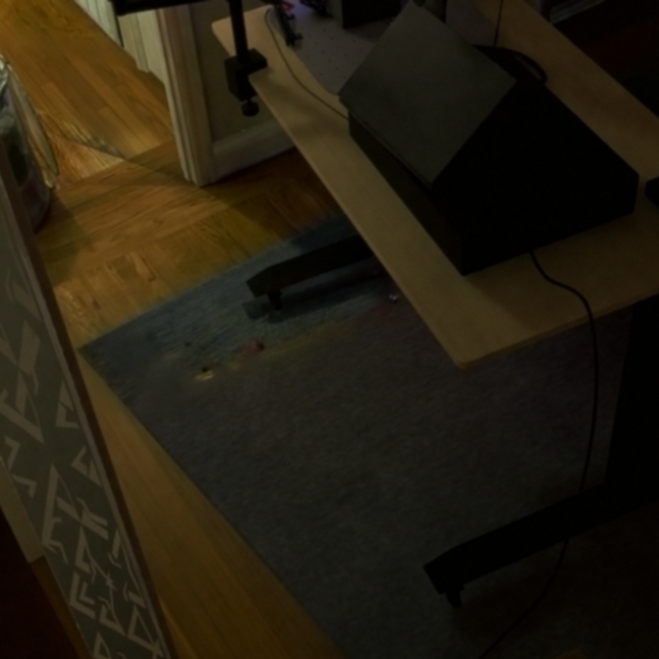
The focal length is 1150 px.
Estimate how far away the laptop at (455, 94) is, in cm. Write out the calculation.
Physical span ≈ 23.7 cm
Opposite edges: (402, 162), (486, 56)
Apparent span = √((486 − 402)² + (162 − 56)²) = 135 px
Distance = focal length × physical span ÷ apparent span = 1150 × 23.7 ÷ 135 = 201.9 cm
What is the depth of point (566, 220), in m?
2.03
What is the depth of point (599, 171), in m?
2.05
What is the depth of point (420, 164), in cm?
206.2
